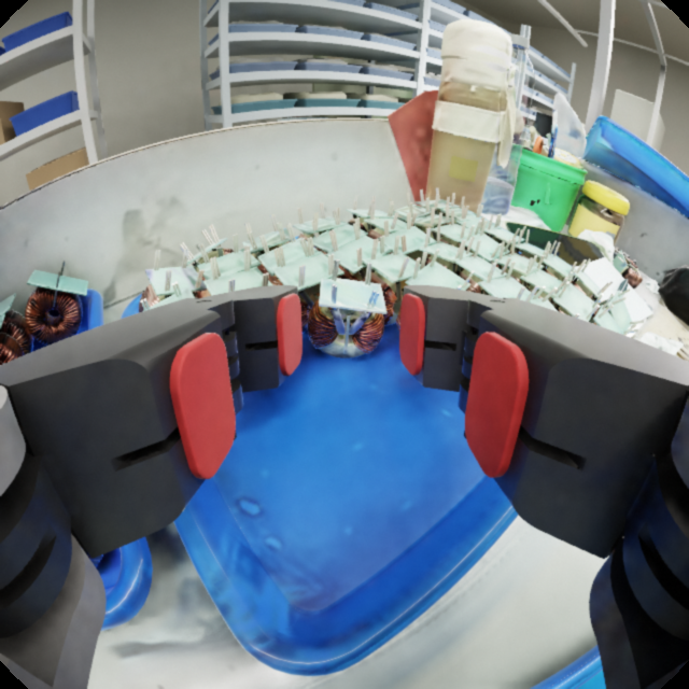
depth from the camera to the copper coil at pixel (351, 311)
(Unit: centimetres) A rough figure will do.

The depth is 17 centimetres.

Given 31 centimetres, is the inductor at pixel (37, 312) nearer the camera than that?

yes

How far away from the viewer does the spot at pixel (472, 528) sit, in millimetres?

The spot at pixel (472, 528) sits about 100 millimetres away.

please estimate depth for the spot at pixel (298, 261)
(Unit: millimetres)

Depth: 190 millimetres.

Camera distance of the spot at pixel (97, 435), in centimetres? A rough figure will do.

It's roughly 5 centimetres from the lens.

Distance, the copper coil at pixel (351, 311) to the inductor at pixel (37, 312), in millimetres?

Straight line: 227 millimetres.

